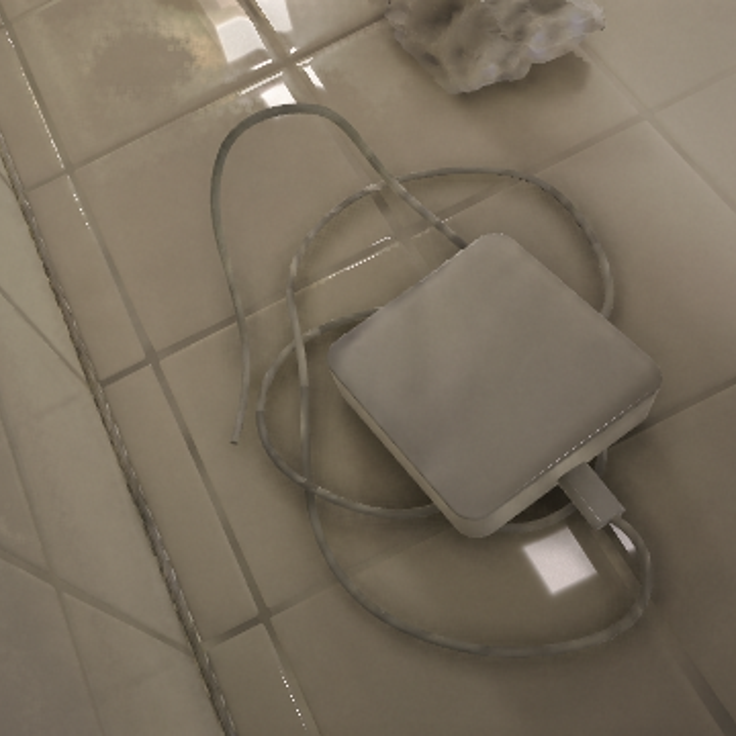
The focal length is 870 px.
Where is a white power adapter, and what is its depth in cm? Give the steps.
Location: (501, 330)
Opposite edges: (417, 284), (615, 514)
Size in pixels = sqrt((615 - 417)^2 + (514 - 284)^2) = 303 px
Real size: about 9.7 cm
Depth = focal length * real size / size in pixels = 870 * 9.7 / 303 = 27.9 cm
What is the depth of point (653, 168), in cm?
33.6
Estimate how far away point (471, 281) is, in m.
0.294
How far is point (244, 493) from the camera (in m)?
0.311
